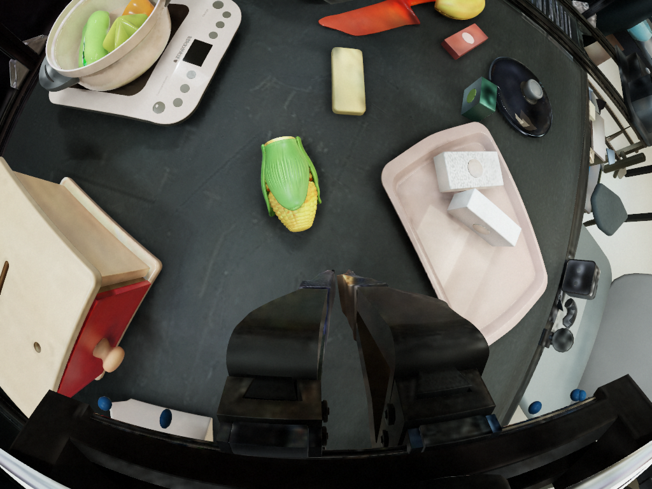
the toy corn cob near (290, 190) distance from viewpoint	216 millimetres
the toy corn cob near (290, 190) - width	35 millimetres
